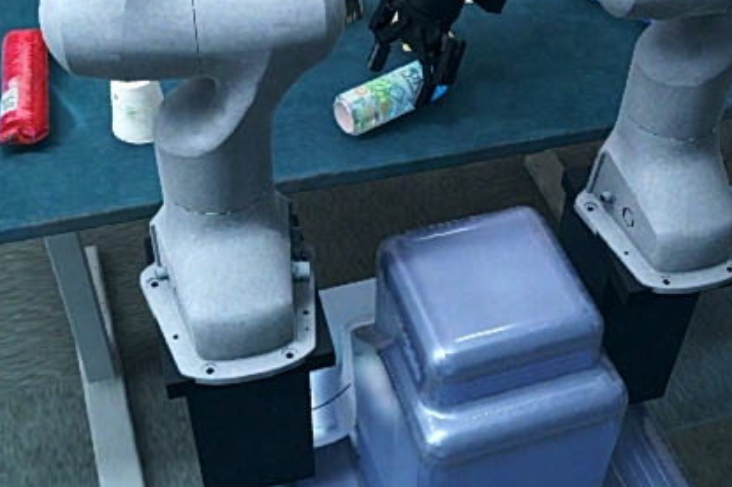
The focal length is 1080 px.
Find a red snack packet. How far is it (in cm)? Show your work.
Position in the image: (29, 113)
Opposite edges: (1, 87), (47, 87)
Size in pixels = 47 - 1 = 46 px
Physical size ≈ 5.6 cm
Distance from the camera = focal length × physical size / size in pixels = 1080 × 5.6 / 46 = 131.5 cm
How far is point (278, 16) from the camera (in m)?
0.899
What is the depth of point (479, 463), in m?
1.150
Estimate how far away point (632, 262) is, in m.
1.214
